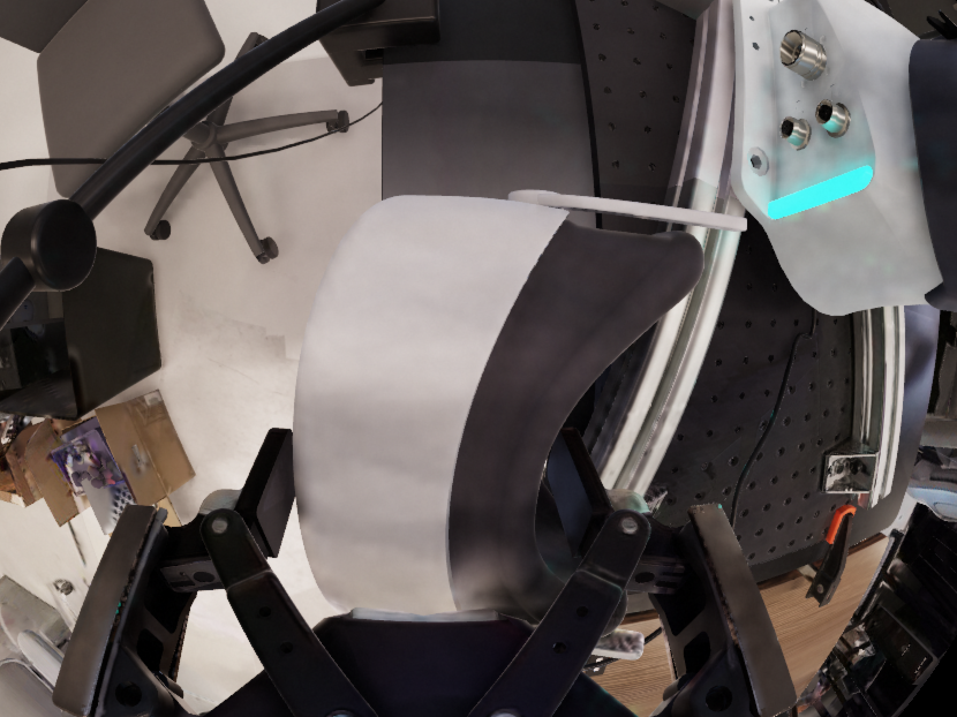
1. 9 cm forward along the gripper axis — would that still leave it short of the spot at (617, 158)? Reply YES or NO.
YES
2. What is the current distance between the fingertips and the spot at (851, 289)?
~23.4 cm
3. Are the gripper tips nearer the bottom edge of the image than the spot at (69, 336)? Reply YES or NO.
YES
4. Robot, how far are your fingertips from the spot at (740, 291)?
~23.9 cm
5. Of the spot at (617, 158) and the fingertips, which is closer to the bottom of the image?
the fingertips
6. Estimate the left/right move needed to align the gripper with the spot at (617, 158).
12.0 cm to the right
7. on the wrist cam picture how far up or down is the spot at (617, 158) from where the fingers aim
8.6 cm up
